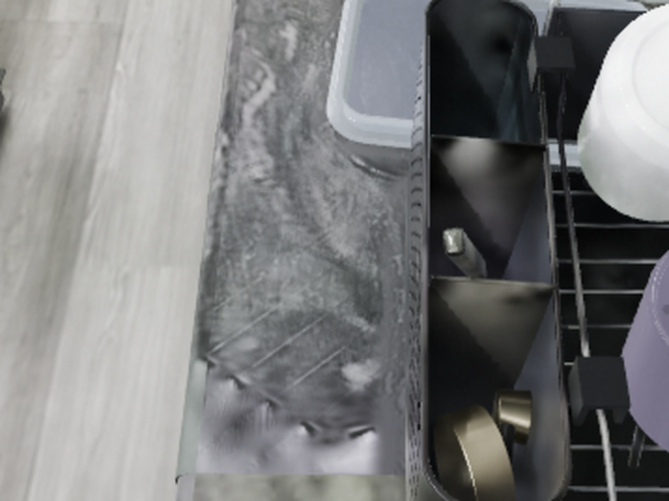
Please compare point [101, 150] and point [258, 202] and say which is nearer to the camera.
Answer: point [258, 202]
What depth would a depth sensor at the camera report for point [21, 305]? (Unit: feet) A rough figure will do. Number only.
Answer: 5
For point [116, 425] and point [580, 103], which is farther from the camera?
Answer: point [116, 425]
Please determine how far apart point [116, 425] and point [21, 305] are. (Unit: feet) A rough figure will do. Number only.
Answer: 1
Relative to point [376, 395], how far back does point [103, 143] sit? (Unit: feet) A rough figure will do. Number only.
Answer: 4
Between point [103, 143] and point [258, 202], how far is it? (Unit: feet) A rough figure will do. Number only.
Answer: 4
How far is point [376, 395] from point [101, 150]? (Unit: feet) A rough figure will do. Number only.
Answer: 4
